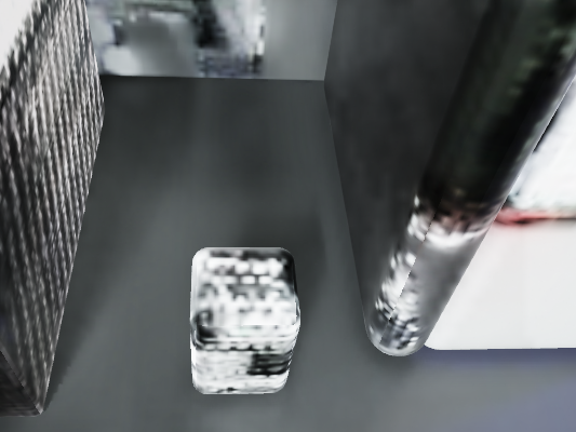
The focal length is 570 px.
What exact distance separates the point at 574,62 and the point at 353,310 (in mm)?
153

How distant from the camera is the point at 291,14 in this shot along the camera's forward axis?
32.5 cm

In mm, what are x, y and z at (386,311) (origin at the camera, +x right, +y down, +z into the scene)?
(36, 36, 215)

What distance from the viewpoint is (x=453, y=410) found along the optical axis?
23.0 cm

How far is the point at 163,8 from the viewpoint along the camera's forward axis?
1.036 ft

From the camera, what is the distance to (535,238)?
0.593ft

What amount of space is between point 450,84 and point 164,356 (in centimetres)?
15.5

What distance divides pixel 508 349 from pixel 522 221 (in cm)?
9.8

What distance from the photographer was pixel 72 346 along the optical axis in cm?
23.2

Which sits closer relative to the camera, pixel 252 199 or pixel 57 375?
pixel 57 375

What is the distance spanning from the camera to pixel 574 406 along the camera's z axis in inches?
9.31

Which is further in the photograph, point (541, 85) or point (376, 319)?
point (376, 319)

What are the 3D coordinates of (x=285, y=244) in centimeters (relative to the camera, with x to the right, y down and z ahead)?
(-0.1, 1.4, 27.6)

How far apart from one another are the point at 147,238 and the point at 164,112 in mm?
92

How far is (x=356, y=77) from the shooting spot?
10.09 inches

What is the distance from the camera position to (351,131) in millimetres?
265

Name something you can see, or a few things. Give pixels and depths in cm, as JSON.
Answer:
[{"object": "small container", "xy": [228, 316], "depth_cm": 18.5}]

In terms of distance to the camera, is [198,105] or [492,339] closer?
[492,339]
